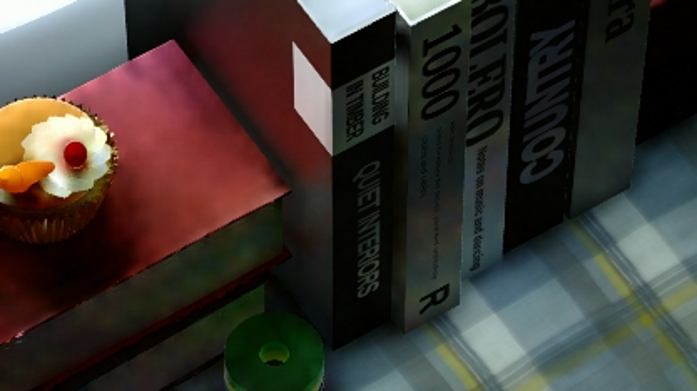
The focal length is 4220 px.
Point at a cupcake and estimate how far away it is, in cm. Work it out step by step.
Position in the image: (42, 146)
Edges: (59, 100), (59, 242)
Apparent span = 242 - 100 = 142 px
Physical span ≈ 6.1 cm
Distance from the camera = focal length · physical span / apparent span = 4220 · 6.1 / 142 = 181.3 cm
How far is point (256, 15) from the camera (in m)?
1.786
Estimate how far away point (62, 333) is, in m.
1.822
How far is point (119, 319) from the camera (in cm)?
184.2
